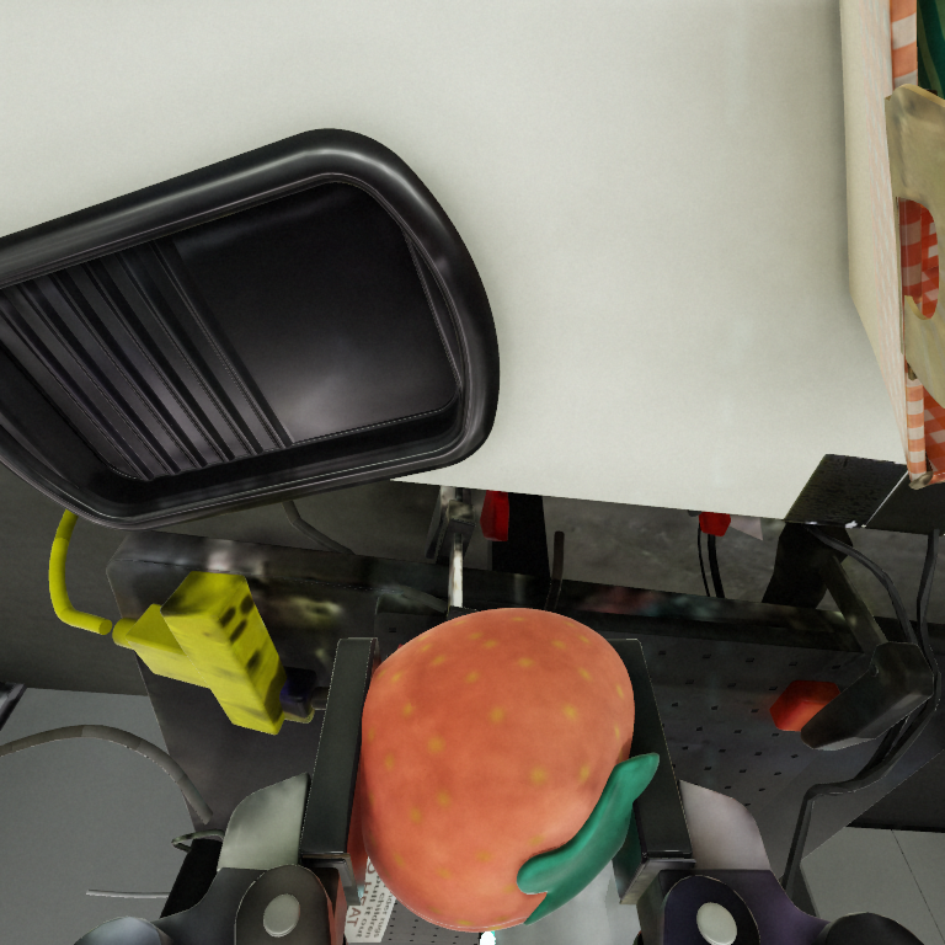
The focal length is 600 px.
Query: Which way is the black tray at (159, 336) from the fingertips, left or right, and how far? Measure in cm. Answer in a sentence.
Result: To line the gripper up with the black tray at (159, 336), it needs to move 15.1cm left.
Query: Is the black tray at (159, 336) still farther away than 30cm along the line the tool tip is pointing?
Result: no
